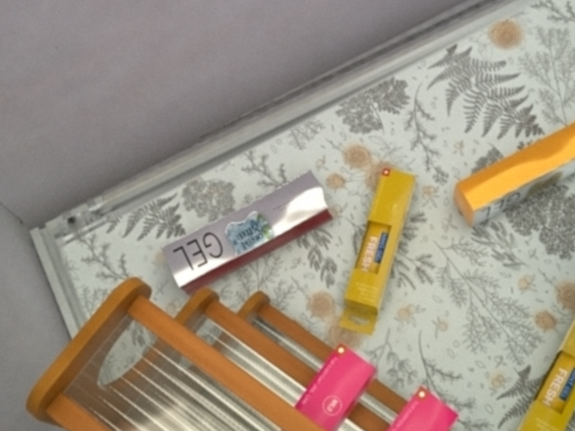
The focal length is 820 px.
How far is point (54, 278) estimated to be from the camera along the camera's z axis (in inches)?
36.71

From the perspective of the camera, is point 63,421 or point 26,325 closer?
point 63,421

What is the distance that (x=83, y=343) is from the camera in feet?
1.847

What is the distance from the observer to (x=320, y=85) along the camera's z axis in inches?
40.15

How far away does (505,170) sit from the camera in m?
0.845

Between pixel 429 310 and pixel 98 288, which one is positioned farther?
pixel 98 288

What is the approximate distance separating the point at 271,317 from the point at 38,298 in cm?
24.4

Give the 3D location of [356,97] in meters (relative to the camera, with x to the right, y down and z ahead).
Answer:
(0.082, -0.139, 0.955)

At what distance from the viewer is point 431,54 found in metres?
0.964

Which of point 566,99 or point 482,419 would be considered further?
point 566,99

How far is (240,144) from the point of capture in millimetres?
951

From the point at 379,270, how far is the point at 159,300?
0.792 feet

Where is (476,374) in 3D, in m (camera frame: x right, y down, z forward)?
(0.192, 0.162, 0.824)

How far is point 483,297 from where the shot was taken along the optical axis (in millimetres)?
851

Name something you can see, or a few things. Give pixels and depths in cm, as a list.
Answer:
- orange toothpaste box (548,159): 84.3 cm
- pink toothpaste box (337,384): 64.6 cm
- yellow toothpaste box (536,425): 76.6 cm

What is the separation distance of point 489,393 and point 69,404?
0.433 m

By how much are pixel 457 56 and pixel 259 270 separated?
0.348 metres

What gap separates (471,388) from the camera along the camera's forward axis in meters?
0.820
